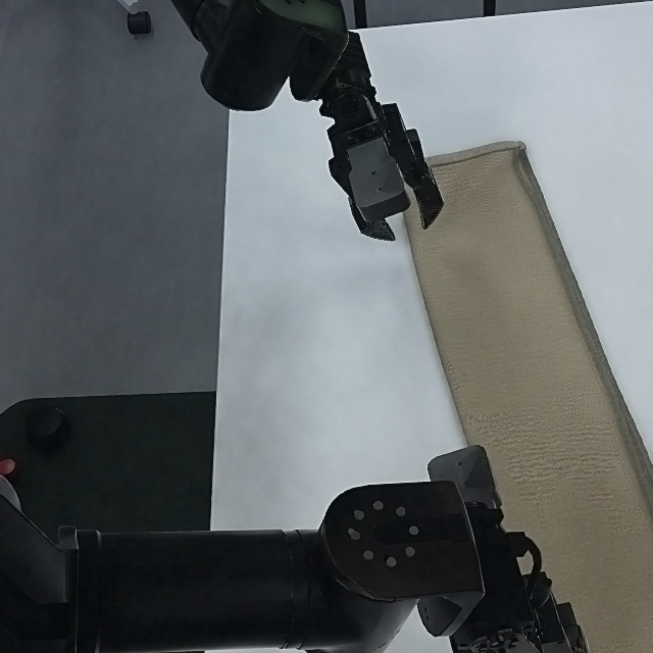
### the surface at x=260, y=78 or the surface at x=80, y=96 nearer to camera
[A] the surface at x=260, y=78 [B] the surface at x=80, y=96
A

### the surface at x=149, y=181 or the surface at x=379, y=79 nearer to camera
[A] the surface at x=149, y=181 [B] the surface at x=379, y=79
B

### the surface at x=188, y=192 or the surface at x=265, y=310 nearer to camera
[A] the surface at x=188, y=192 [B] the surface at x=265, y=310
B

